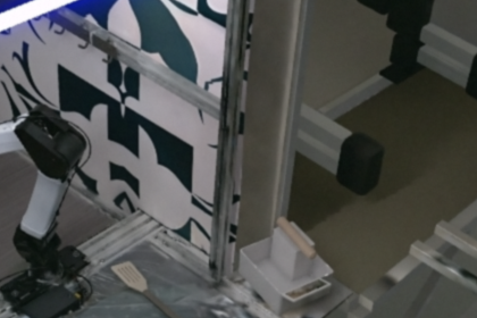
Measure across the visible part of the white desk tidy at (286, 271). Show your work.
Actual size ≈ 18.9 cm
Opposite edges: (259, 241), (312, 300)
Size in the image = sqrt((312 - 259)^2 + (300 - 241)^2) = 79 px
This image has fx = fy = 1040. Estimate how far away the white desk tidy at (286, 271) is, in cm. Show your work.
Depth = focal length * actual size / size in the image = 1040 * 18.9 / 79 = 248.8 cm
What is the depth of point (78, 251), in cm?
237.7
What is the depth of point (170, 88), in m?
2.188
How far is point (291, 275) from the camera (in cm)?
244.1
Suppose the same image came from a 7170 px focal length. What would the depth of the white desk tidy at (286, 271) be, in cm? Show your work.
Depth = focal length * actual size / size in the image = 7170 * 18.9 / 79 = 1715.4 cm
